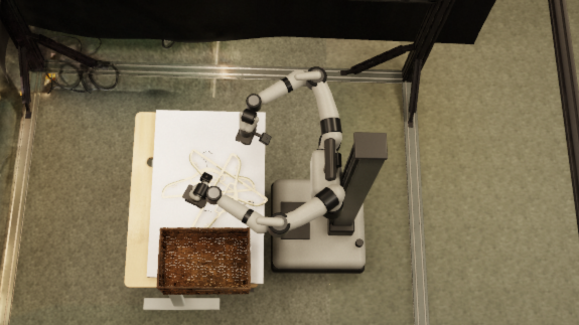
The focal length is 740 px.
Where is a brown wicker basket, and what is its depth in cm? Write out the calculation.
Pixel: (240, 287)
Edges: (158, 261), (250, 261)
Size in the image = 250 - 158 = 92 px
Physical size ≈ 39.3 cm
Distance from the camera = focal length × physical size / size in the image = 740 × 39.3 / 92 = 316.1 cm
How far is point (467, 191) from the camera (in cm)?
416.5
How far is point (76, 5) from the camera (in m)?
4.04
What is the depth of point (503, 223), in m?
4.12
